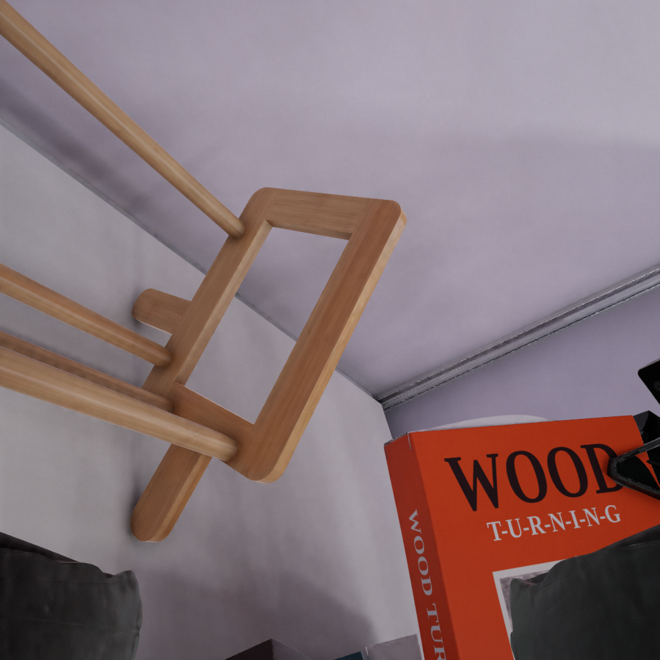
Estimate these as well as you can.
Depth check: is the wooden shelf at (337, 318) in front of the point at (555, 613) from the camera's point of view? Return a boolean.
false
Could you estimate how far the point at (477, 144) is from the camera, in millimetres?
around 560 mm
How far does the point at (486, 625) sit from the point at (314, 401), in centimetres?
around 15.6 cm
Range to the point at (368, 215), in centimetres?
around 33.9 cm
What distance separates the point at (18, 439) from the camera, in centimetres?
around 28.7 cm
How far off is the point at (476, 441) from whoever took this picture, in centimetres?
around 32.0 cm
